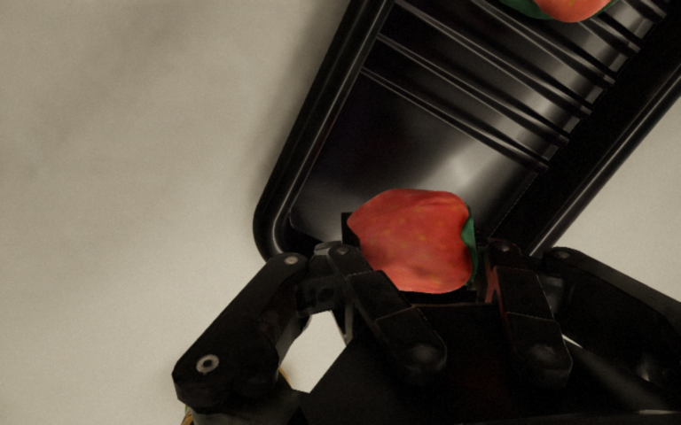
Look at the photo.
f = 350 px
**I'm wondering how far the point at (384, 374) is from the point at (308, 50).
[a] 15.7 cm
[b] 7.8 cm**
a

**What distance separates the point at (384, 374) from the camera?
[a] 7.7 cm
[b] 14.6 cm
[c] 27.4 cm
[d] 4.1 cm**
a

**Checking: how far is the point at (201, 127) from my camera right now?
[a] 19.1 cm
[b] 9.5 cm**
a

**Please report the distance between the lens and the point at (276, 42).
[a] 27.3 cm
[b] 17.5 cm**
b

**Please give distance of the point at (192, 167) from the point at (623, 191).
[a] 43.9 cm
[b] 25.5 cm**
b

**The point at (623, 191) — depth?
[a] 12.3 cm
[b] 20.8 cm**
b

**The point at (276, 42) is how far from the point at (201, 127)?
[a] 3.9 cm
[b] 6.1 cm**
b

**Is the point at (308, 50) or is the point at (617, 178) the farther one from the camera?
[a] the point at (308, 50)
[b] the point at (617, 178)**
b

